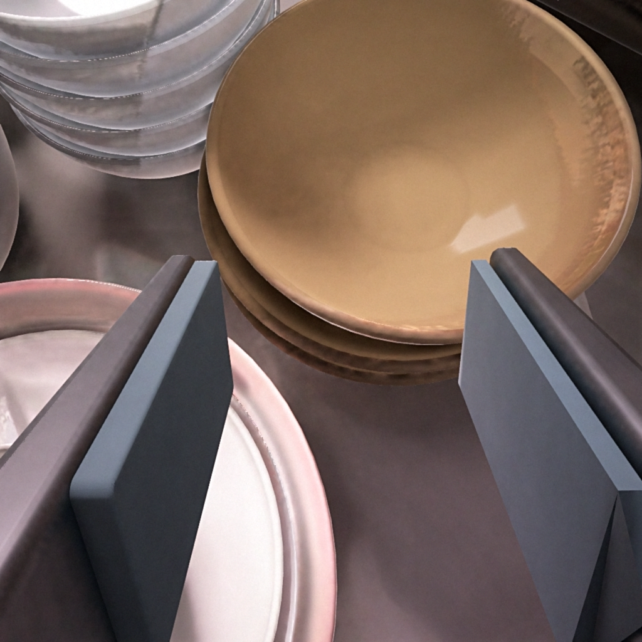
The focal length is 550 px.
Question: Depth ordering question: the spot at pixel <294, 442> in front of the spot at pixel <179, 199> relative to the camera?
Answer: Yes

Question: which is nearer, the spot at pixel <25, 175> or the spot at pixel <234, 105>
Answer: The spot at pixel <234, 105>

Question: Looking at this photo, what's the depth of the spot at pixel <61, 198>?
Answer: 263 mm

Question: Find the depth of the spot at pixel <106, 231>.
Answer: 257 mm

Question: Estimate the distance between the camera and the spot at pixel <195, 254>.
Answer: 253 mm

